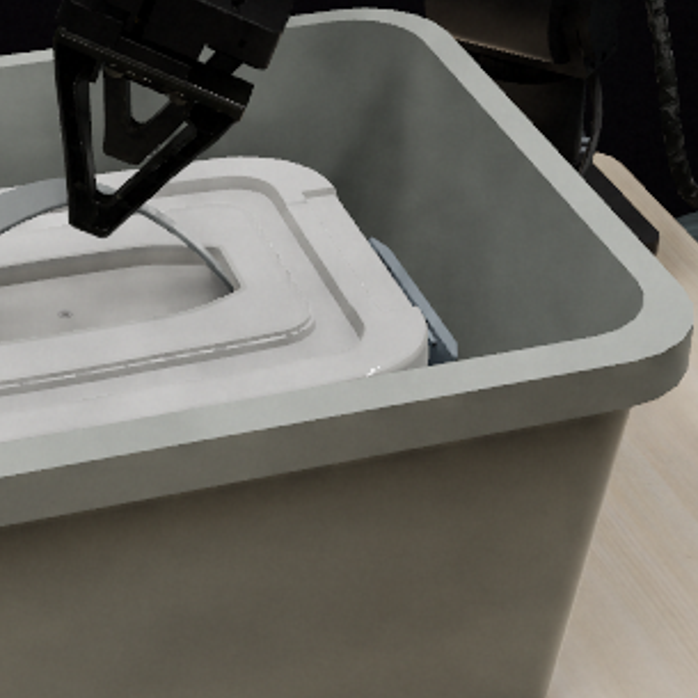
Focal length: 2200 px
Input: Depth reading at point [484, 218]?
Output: Roughly 850mm
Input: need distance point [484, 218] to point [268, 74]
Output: Roughly 120mm
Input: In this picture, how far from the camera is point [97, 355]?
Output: Roughly 763mm
